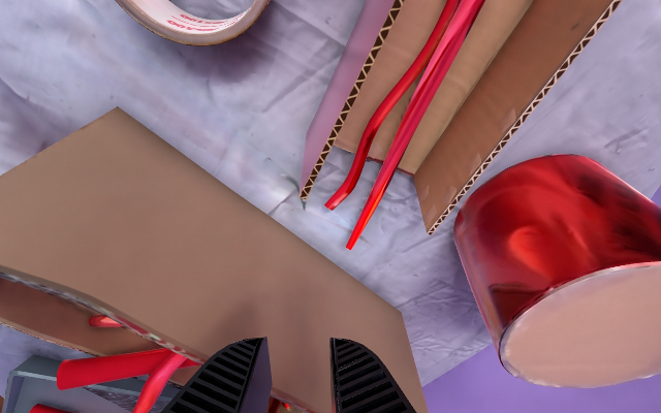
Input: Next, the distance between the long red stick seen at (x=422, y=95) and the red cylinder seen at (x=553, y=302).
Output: 14.4 centimeters
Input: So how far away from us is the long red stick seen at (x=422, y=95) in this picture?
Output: 22.1 centimeters
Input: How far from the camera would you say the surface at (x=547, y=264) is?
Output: 21.1 centimeters
